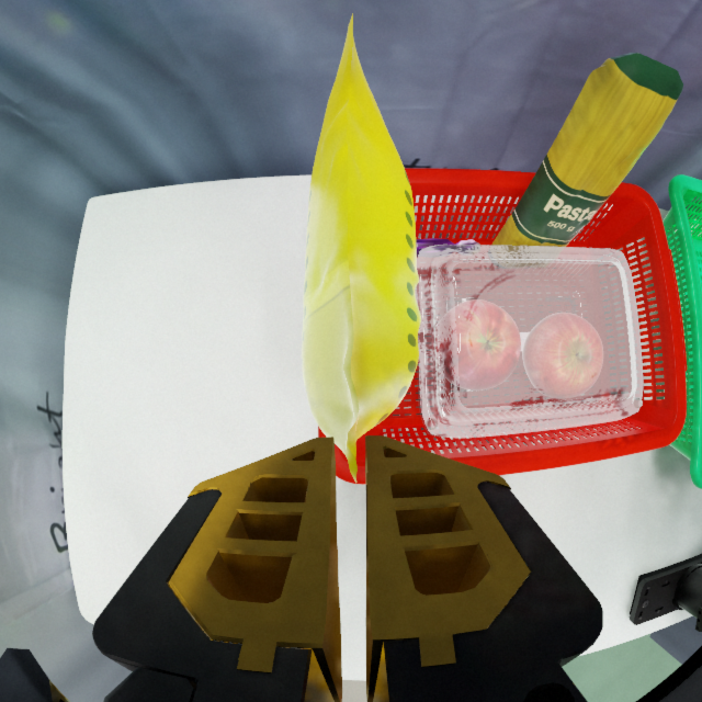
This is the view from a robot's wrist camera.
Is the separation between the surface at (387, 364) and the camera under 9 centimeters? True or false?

false

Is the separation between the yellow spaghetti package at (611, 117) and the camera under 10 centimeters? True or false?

false

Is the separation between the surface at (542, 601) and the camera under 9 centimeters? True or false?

true

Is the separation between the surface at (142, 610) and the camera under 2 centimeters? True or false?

false

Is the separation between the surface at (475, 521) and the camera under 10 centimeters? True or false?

true

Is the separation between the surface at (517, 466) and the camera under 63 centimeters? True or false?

true

